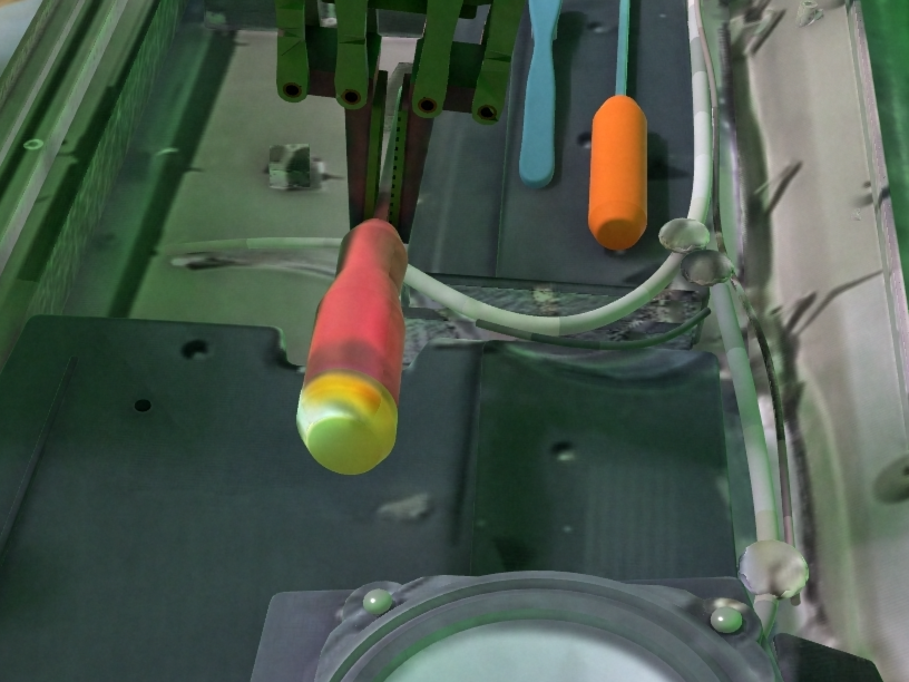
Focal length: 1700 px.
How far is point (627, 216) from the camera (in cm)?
66.7
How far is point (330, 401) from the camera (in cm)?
47.6
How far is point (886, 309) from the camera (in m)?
0.630
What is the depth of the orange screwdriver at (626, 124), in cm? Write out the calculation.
Physical span ≈ 2.3 cm
Endpoints: (592, 124), (647, 124)
Apparent span = 647 - 592 = 55 px
Depth = focal length * physical span / apparent span = 1700 * 2.3 / 55 = 71.1 cm
